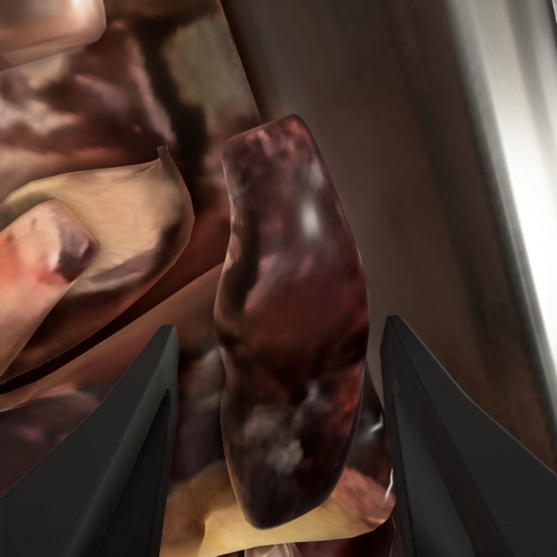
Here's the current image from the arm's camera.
How big is the sideways gap from the hand to the spot at column 160, row 96, and which way?
[a] 0.04 metres to the right
[b] 0.04 metres to the left
b
State the lateral offset of the spot at column 36, row 237 with respect to the gripper tips.
[a] 0.06 metres to the right
[b] 0.06 metres to the left
b
How far must the end effector move forward until its tips are level with the spot at column 160, row 96?
[a] 0.04 metres
[b] 0.06 metres
[c] 0.09 metres
c
What depth does the camera see the spot at column 247, row 62 at?
[a] 0.43 metres
[b] 0.11 metres
[c] 0.22 metres
[d] 0.85 metres
c
Along the approach direction, how far must the gripper still advance to reach the spot at column 36, row 237 in m? Roughly is fine.
0.02 metres.
